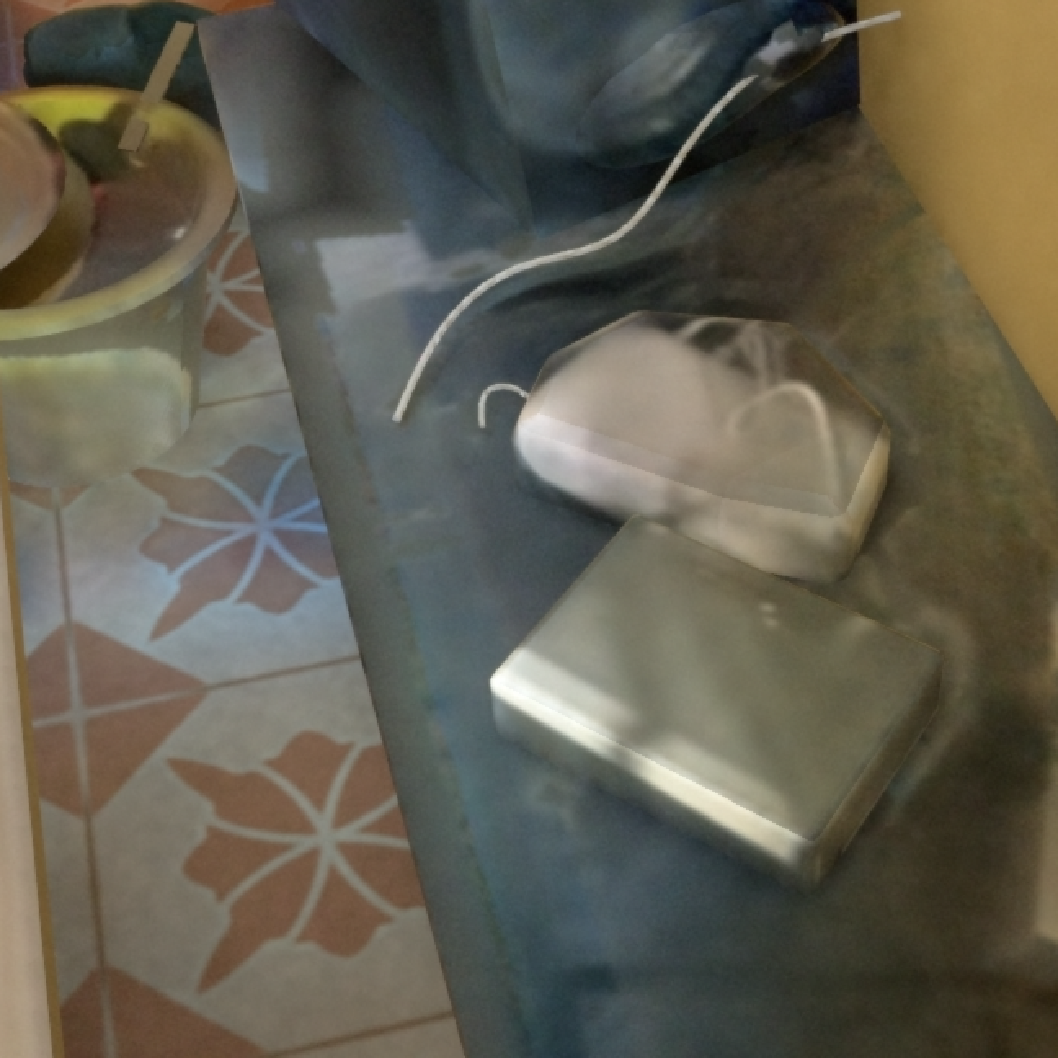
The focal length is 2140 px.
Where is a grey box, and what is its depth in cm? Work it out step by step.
Position in the image: (722, 750)
Endpoints: (553, 606), (889, 782)
Size in pixels = sqrt((889 - 553)^2 + (782 - 606)^2) = 379 px
Physical size: about 17.0 cm
Distance = focal length * physical size / size in pixels = 2140 * 17.0 / 379 = 96.0 cm
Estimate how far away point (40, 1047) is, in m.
0.476
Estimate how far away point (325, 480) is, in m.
1.097
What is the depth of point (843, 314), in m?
1.187
